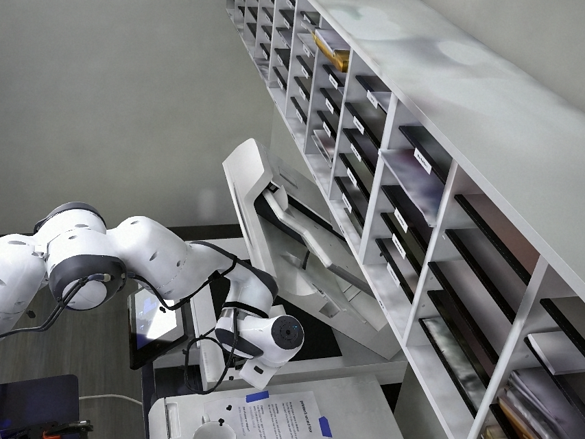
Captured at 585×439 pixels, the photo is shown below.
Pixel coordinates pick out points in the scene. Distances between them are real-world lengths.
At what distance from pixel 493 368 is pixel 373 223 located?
432 millimetres

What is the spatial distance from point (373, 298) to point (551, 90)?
69.6cm

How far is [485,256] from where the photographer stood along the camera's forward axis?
986 mm

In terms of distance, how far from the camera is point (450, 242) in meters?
1.054

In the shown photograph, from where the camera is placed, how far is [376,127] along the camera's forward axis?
1343 mm

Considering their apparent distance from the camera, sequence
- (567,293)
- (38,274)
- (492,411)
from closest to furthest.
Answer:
(567,293)
(492,411)
(38,274)

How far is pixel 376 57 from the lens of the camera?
50.68 inches

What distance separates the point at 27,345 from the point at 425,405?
6.453ft

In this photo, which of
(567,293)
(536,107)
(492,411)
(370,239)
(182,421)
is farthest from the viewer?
(182,421)

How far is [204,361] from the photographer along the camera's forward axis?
160.9 cm

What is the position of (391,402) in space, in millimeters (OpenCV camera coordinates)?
(274, 508, 1772)

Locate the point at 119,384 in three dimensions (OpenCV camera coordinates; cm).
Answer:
(-76.9, 73.4, 279.9)

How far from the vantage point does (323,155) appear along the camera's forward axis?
1618 mm

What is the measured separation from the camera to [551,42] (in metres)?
1.222

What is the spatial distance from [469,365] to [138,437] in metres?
1.900

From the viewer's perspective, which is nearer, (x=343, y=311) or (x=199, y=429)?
(x=199, y=429)

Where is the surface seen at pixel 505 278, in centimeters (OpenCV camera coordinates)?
(31.3, 8.6, 94.5)

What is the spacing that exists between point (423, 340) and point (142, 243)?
53.8 centimetres

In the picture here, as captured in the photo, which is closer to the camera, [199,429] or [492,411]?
[492,411]

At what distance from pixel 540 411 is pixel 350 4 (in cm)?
113.9

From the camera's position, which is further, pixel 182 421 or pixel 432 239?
pixel 182 421

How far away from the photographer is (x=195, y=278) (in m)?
1.147

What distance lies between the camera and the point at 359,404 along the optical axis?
5.127 ft
